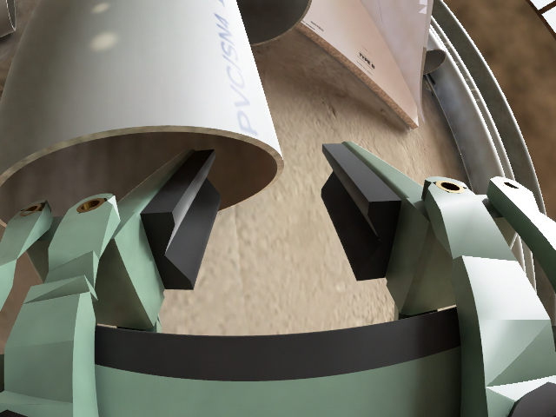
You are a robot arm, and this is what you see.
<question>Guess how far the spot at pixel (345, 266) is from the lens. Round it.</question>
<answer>21 centimetres from the camera.</answer>
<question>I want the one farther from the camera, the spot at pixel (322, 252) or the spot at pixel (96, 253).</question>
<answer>I think the spot at pixel (322, 252).</answer>
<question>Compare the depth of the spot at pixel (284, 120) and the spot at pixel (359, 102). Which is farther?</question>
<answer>The spot at pixel (359, 102) sits farther back.</answer>
